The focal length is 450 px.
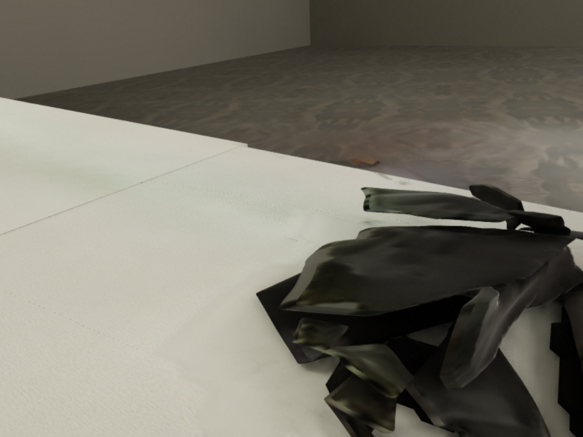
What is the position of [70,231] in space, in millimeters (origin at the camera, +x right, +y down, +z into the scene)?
(-211, 12, 422)

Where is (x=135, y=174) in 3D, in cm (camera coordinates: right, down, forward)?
(-19.7, -5.5, 56.1)

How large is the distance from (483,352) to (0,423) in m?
0.239

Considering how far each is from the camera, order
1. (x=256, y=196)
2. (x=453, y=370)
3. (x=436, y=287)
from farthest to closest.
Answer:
(x=256, y=196)
(x=436, y=287)
(x=453, y=370)

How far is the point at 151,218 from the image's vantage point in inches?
17.27

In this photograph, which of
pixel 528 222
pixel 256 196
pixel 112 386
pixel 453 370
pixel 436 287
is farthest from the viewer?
pixel 256 196

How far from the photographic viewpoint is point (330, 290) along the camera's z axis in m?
0.220

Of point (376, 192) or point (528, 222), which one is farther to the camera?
point (376, 192)

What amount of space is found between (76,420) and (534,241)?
0.900 ft

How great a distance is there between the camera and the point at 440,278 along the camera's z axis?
228 mm

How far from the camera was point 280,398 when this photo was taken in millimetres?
230

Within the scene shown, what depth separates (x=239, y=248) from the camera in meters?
0.377

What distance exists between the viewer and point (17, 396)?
238 millimetres

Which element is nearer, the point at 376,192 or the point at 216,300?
the point at 216,300

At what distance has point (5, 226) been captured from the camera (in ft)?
1.442

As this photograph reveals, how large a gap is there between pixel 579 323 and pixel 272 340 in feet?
0.551

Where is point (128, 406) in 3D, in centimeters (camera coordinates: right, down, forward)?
(-8.5, 9.8, 23.0)

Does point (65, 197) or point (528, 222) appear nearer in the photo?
point (528, 222)

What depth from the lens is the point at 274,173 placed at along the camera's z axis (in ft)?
1.770

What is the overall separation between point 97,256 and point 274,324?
185mm

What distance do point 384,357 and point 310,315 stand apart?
81mm

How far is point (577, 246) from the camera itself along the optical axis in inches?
13.93

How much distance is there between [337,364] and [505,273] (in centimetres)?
10.0
